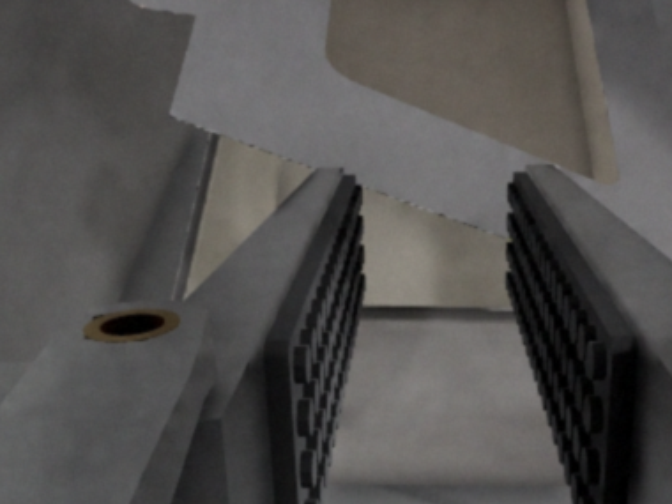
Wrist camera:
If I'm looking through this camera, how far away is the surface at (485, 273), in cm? 28.8 cm.
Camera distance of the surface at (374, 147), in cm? It's roughly 15.5 cm from the lens.
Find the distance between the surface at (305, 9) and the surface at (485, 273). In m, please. roughly 0.142 m
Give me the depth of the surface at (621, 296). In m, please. Approximately 0.070 m.
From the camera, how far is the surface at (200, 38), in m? 0.153 m or so.
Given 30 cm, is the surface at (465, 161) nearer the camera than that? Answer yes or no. Yes
